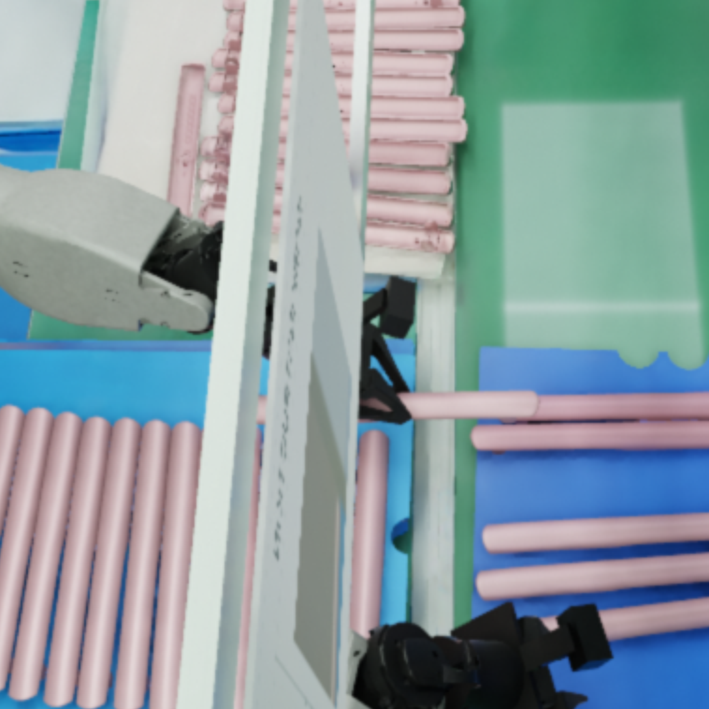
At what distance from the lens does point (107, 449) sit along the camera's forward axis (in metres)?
1.091

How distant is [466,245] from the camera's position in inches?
48.33

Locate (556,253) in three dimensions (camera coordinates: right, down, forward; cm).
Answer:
(21.2, -10.5, 121.4)

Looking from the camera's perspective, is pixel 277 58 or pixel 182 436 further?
pixel 182 436

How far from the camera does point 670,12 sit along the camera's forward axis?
4.406 ft

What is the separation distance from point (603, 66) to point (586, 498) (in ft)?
1.703

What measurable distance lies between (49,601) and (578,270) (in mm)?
617

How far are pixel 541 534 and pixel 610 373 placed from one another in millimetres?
188

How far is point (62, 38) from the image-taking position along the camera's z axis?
157.4 cm

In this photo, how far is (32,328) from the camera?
122.2 cm

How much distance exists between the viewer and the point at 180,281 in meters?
0.908

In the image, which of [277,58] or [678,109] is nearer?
[277,58]

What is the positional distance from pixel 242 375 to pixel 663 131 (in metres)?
1.074

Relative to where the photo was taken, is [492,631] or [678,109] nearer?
[492,631]

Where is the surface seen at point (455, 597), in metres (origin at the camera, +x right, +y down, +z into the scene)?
(0.094, 0.226, 1.060)

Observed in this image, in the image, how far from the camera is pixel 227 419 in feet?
0.934

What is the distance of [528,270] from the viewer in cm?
120.8
